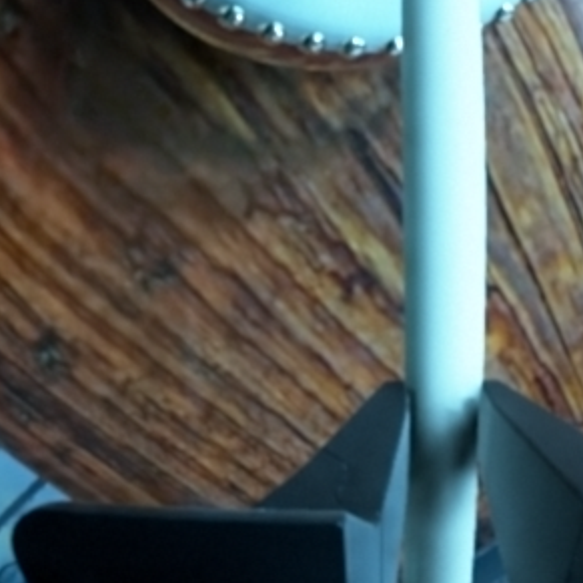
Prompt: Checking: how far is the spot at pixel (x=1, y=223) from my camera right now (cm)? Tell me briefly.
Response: Around 28.2 centimetres.

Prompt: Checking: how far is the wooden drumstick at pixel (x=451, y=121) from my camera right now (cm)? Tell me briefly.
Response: Around 9.7 centimetres.

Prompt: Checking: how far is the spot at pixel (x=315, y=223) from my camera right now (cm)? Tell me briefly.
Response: Around 30.9 centimetres.

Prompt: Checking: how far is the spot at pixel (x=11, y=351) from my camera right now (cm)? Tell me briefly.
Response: Around 30.8 centimetres.

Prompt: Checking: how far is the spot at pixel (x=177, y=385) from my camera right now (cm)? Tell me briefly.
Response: Around 33.3 centimetres.

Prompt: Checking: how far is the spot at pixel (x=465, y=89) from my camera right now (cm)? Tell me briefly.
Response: Around 9.8 centimetres.

